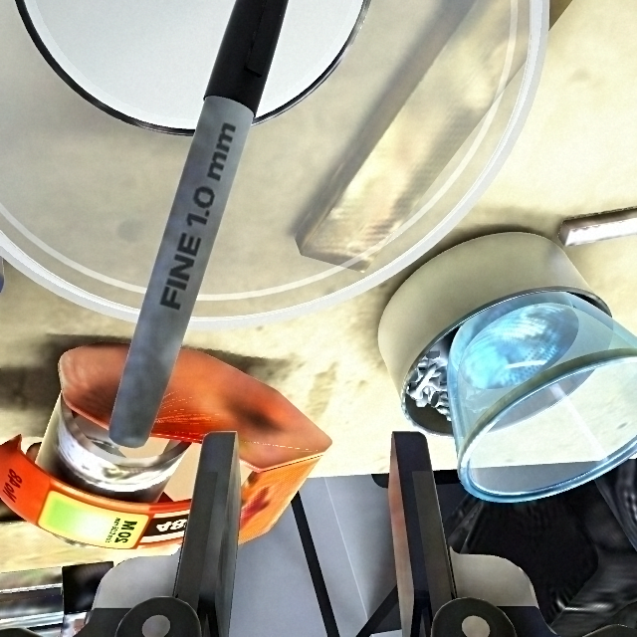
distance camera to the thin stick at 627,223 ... 0.281 meters.
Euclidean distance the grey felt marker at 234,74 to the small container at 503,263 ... 0.134 meters.
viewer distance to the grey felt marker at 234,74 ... 0.162 meters.
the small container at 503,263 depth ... 0.262 meters.
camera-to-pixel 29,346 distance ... 0.254 meters.
